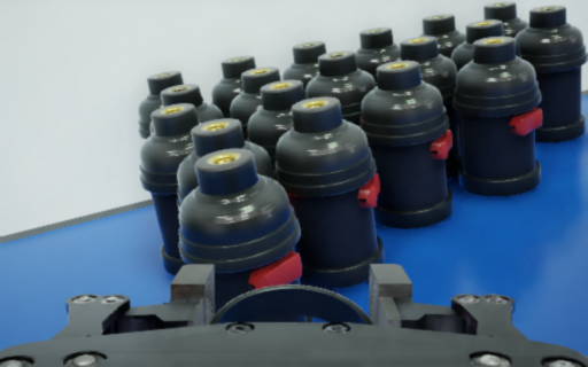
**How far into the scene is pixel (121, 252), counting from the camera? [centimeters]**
around 33.5 cm

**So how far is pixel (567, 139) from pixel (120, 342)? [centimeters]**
around 33.4 cm

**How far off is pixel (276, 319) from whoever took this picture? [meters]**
around 0.222 m

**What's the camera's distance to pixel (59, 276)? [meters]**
around 0.321 m

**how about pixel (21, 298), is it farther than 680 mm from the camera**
no

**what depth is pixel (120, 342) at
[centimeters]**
around 10.6 cm

